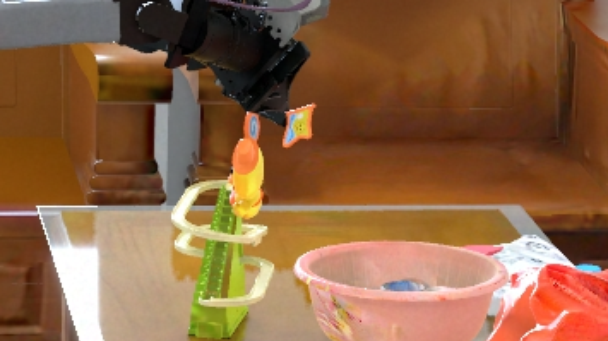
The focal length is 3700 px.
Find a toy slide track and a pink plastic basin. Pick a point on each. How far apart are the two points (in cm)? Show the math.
Toy slide track: at (213, 321), depth: about 447.6 cm
Pink plastic basin: at (336, 276), depth: about 453.6 cm
Gap in the image plane: about 15.6 cm
Depth gap = 453.6 - 447.6 = 6.0 cm
Straight-line distance = sqrt(gap in the image plane^2 + depth gap^2) = sqrt(15.6^2 + 6.0^2) = 16.7 cm
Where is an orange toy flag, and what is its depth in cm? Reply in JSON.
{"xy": [302, 115], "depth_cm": 435.0}
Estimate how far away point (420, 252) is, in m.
4.57
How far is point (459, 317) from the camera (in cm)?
439.5
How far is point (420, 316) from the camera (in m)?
4.37
